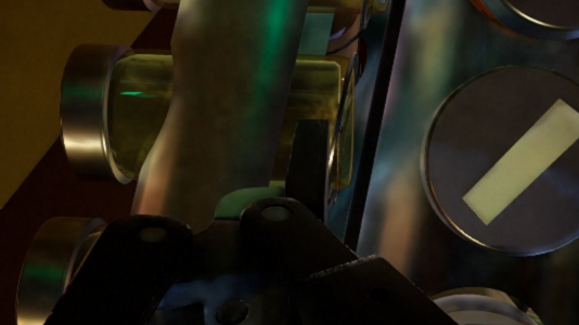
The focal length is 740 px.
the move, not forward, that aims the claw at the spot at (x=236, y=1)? left: 6 cm, then up: 2 cm
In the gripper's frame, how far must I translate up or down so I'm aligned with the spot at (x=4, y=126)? down: 4 cm
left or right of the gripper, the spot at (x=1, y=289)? left
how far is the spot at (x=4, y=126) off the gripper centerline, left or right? left: 15 cm
